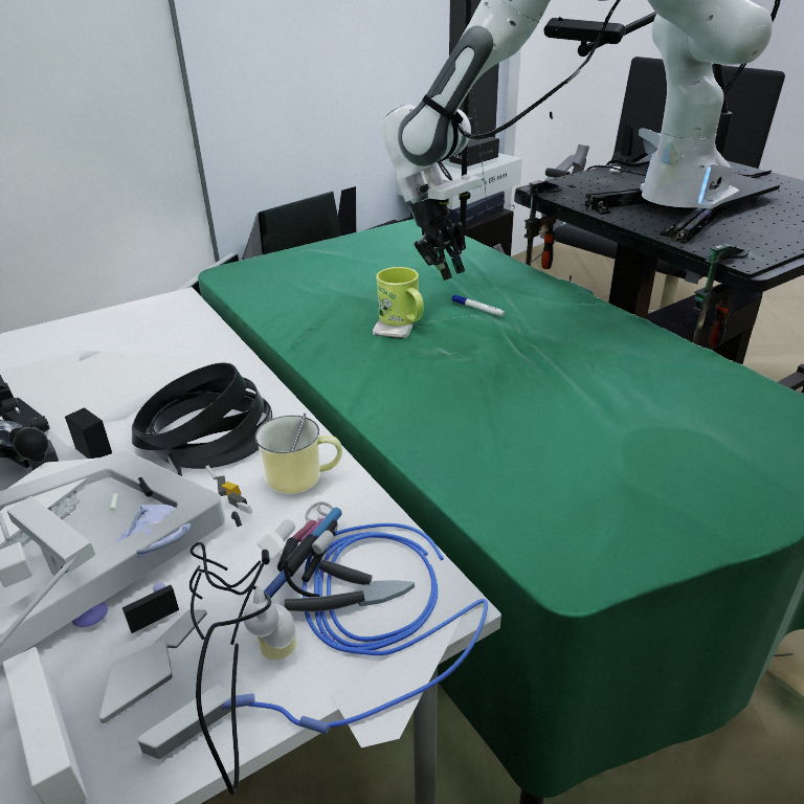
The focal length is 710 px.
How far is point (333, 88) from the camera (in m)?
2.635
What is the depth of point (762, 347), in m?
2.867
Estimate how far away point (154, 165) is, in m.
2.287
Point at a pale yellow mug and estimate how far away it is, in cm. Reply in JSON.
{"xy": [280, 430], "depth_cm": 111.2}
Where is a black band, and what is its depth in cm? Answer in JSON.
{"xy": [222, 446], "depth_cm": 112.1}
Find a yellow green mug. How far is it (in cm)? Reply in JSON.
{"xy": [405, 292], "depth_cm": 142.4}
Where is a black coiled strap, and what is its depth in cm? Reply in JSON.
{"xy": [238, 453], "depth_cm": 114.8}
